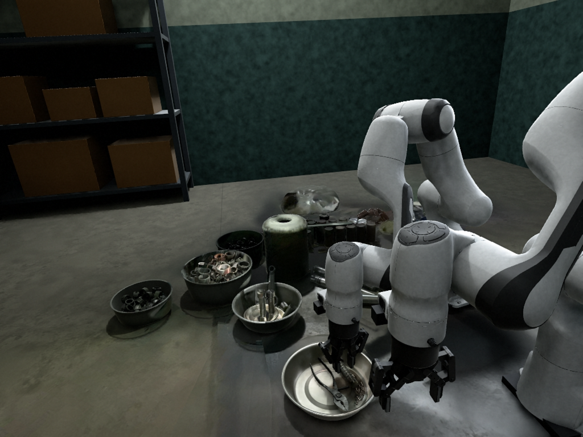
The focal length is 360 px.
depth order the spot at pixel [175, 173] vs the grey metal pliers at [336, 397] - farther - the spot at pixel [175, 173]
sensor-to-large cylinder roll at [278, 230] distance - 132 cm
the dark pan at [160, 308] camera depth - 119 cm
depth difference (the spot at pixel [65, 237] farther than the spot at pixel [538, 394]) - 117 cm
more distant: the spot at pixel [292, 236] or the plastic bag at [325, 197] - the plastic bag at [325, 197]
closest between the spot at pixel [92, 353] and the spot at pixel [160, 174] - the spot at pixel [92, 353]
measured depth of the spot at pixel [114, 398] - 92 cm
